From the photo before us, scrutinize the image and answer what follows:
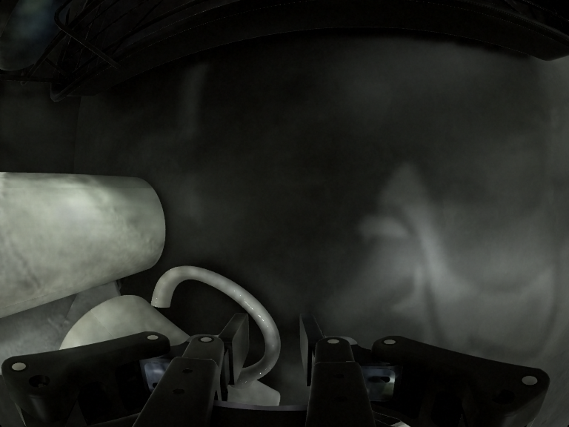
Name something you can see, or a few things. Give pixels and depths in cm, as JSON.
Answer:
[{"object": "black dish rack", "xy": [163, 16], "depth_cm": 8.2}]

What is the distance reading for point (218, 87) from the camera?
0.126 m

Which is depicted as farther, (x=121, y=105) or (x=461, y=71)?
(x=121, y=105)

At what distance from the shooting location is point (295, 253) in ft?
0.393

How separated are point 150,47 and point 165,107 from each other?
0.047 meters

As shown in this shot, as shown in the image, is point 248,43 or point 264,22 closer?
point 264,22

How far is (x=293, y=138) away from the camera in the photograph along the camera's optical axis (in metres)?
0.116

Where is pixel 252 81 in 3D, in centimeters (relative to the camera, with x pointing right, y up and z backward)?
(-1.8, 7.2, -12.0)

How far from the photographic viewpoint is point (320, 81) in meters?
0.110

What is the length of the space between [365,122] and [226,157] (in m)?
0.074

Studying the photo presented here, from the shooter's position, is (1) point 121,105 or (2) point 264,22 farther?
(1) point 121,105

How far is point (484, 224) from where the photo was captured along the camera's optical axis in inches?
3.65

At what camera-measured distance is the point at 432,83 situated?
9.5 centimetres

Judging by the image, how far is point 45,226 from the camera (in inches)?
2.55

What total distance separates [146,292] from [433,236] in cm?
18.5

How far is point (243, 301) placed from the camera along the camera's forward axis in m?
0.111

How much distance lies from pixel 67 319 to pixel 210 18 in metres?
0.165

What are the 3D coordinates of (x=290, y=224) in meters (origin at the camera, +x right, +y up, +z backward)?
(0.003, -0.005, -0.120)
